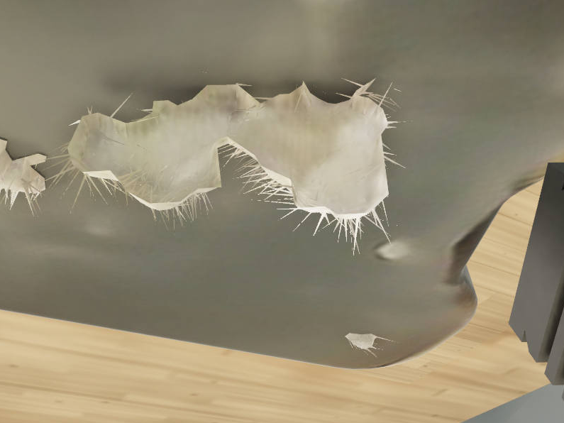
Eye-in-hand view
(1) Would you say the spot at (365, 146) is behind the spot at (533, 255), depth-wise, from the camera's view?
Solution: yes
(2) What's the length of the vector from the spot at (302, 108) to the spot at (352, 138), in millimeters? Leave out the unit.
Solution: 13
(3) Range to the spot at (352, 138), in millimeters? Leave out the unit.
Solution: 111
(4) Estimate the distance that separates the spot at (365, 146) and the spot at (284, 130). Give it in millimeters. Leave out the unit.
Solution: 17
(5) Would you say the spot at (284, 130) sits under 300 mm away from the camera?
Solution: yes
